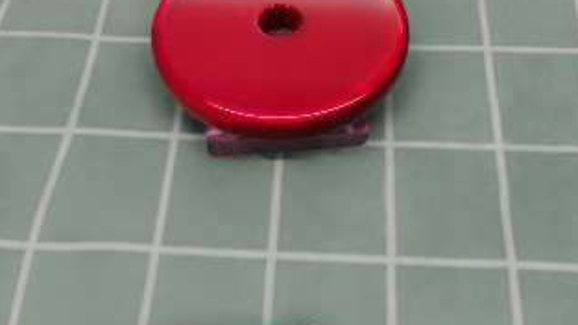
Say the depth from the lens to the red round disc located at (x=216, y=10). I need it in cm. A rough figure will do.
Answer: 31 cm
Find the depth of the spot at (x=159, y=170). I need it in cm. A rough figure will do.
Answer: 29 cm
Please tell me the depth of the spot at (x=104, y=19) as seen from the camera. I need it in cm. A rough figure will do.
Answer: 34 cm
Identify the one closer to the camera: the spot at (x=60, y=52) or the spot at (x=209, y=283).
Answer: The spot at (x=209, y=283)
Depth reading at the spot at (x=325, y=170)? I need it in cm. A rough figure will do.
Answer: 29 cm
